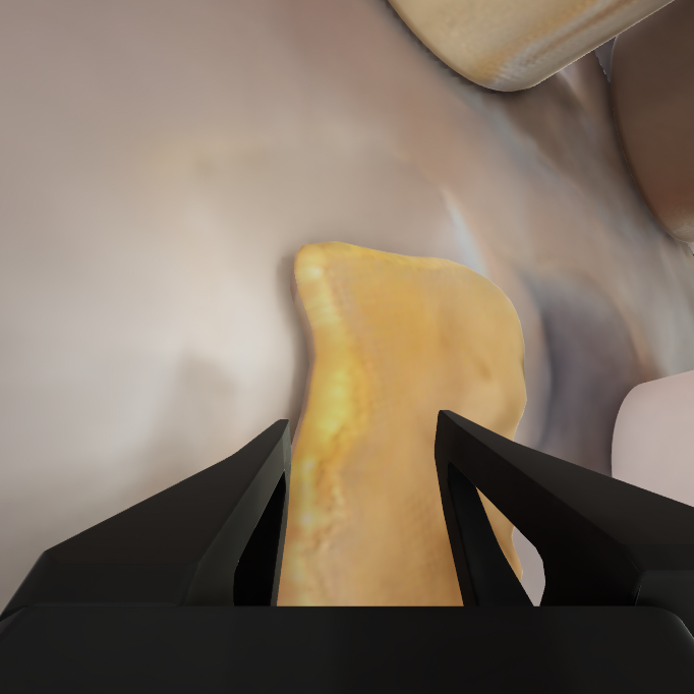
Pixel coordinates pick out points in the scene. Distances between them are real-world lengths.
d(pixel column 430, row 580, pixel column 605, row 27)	0.256 m
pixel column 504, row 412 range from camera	0.207 m
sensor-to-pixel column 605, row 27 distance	0.232 m
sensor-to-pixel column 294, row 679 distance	0.042 m
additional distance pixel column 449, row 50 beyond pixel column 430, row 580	0.079 m
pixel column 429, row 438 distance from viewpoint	0.175 m
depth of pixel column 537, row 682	0.042 m
